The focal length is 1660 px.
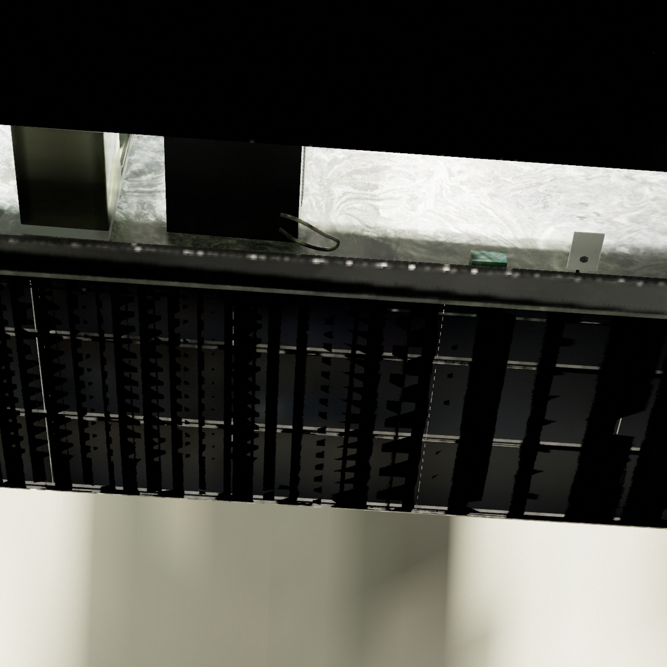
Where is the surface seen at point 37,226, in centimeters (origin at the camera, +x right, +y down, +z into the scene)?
(-70.8, -25.6, 395.6)

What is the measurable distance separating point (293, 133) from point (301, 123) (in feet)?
0.115

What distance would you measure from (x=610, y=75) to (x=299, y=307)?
3.186 ft

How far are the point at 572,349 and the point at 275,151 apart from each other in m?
0.872

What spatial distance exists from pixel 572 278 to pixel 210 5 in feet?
3.569

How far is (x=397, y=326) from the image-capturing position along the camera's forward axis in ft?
13.010

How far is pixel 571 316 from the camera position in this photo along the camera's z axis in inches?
154.12

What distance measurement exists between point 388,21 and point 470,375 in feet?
3.550

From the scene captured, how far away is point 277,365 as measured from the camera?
4.082 metres

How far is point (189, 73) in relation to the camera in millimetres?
3429

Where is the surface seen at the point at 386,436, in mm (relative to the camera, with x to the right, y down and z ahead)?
(138, 266, 4271)

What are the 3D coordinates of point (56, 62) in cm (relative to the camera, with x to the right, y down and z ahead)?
(-57.3, -56.2, 342.7)

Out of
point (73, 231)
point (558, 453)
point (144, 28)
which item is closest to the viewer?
point (144, 28)

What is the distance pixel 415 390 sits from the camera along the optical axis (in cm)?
412.6

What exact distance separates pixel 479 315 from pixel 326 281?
375 mm

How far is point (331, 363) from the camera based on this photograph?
160.76 inches

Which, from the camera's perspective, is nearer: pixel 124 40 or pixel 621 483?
pixel 124 40

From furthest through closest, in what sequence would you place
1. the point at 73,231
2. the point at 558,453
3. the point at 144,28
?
the point at 558,453 > the point at 73,231 > the point at 144,28

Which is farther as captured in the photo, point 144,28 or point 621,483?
point 621,483

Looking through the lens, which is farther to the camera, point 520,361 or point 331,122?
point 520,361

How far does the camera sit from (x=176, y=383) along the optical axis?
4145 mm

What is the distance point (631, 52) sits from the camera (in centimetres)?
333.6

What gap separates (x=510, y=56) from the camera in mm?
3358
